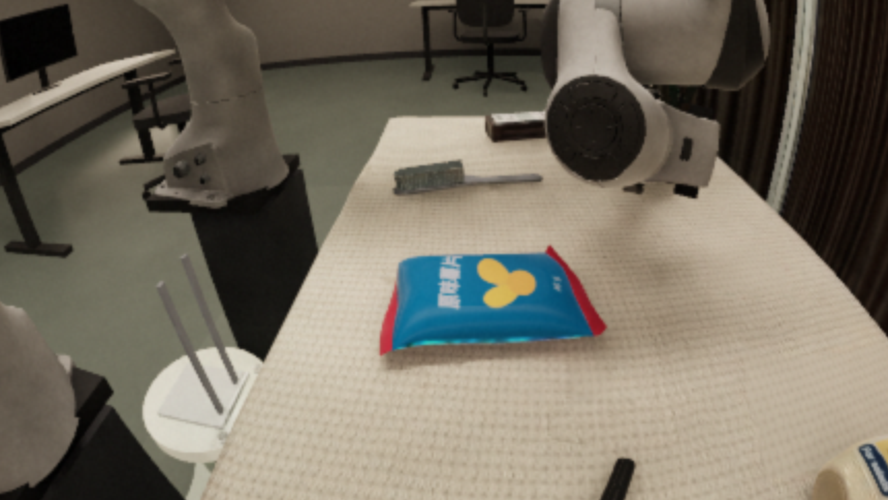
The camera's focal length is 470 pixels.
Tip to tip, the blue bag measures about 17.6 centimetres.
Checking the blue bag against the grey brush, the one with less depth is the blue bag.
